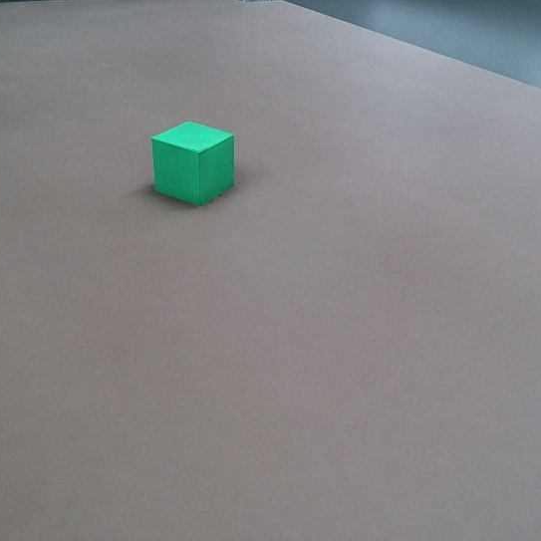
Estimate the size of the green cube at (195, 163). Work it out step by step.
Real span: about 4.9 cm
Endpoints: (153, 163), (233, 163)
Apparent span = 233 - 153 = 80 px
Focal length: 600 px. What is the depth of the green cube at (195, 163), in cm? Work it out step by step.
Depth = focal length * real span / apparent span = 600 * 4.9 / 80 = 36.8 cm
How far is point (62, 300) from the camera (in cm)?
27.9
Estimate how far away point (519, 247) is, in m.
0.35
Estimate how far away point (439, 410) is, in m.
0.24
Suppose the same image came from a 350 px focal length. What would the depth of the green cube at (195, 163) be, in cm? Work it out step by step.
Depth = focal length * real span / apparent span = 350 * 4.9 / 80 = 21.4 cm
